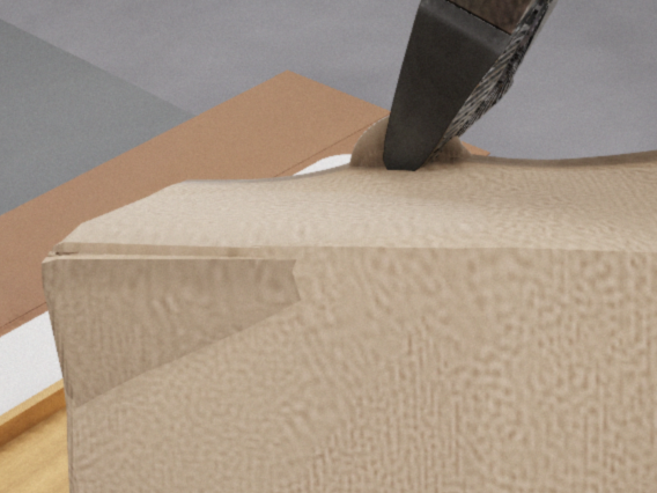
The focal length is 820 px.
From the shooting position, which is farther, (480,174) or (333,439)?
(480,174)

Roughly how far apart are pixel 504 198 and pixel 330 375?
0.065 meters

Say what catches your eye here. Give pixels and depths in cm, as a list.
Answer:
- wooden tray wall [50,398]: 54.9 cm

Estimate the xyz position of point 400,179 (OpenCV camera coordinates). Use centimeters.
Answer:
(2.1, -1.9, 23.8)

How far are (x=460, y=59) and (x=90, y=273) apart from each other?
4.30 inches

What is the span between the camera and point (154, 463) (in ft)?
0.660

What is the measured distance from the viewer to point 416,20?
0.217m

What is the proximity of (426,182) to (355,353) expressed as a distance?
0.069 meters

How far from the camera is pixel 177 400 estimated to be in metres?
0.197

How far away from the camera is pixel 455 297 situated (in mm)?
176

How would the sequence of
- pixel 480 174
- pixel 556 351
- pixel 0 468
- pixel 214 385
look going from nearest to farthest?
pixel 556 351
pixel 214 385
pixel 480 174
pixel 0 468

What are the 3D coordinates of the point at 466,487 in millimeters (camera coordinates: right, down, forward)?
(30, 53, 181)

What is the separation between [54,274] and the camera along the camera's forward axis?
19.0 centimetres

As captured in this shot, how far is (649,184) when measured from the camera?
0.217 meters

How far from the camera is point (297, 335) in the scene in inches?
7.36

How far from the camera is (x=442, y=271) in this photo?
0.576 feet

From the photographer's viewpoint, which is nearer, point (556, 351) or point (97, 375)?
point (556, 351)

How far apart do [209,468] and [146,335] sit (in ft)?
0.117
